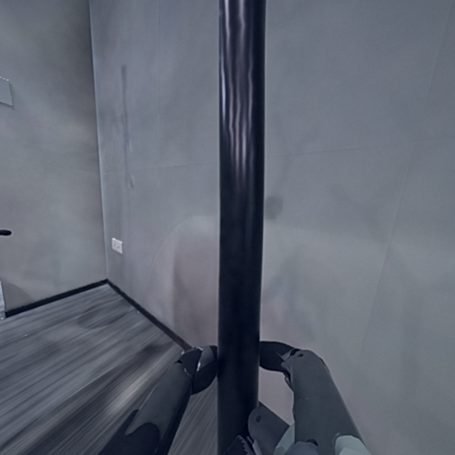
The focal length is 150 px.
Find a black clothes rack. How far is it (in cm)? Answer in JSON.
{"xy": [234, 129], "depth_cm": 6.2}
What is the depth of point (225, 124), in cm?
6.4
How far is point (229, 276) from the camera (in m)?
0.066
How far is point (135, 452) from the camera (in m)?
0.038
